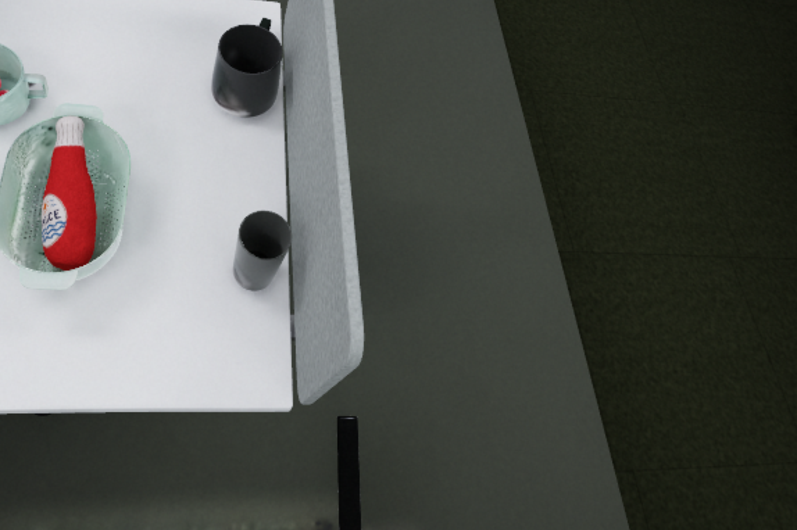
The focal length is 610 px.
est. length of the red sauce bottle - 23.1 cm
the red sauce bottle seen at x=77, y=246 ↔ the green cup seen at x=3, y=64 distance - 38.8 cm
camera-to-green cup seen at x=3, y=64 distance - 104.2 cm
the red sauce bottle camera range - 88.4 cm
